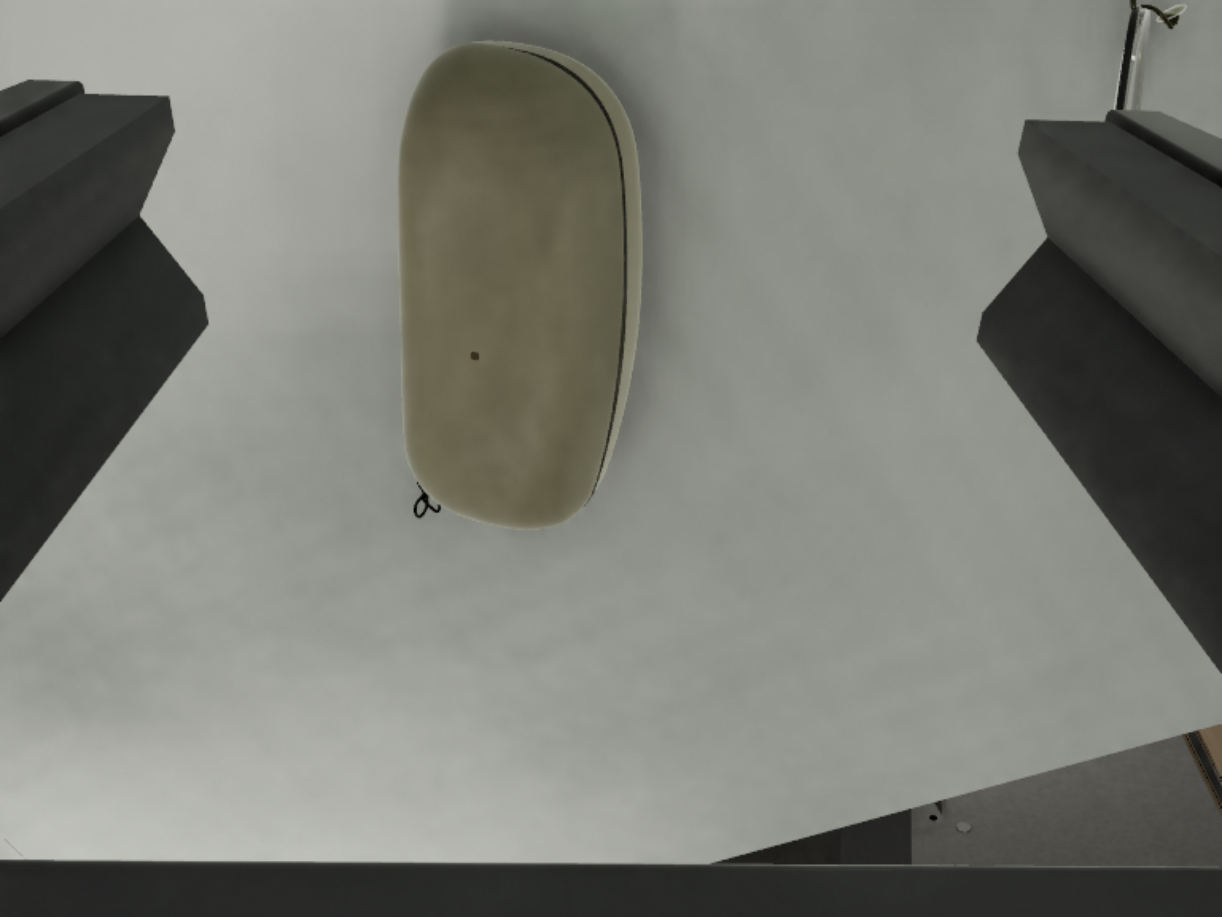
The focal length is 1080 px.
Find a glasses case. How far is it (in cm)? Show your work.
Position in the image: (530, 292)
Edges: (520, 43), (520, 530)
Span in the image = 530 − 43 = 487 px
Actual span ≈ 15.6 cm
Distance = focal length × actual span / span in the image = 1080 × 15.6 / 487 = 34.6 cm
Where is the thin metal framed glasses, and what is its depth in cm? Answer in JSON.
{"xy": [1136, 74], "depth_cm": 30.5}
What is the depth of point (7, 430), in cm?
7.1
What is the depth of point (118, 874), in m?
0.02
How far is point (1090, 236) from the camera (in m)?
0.09
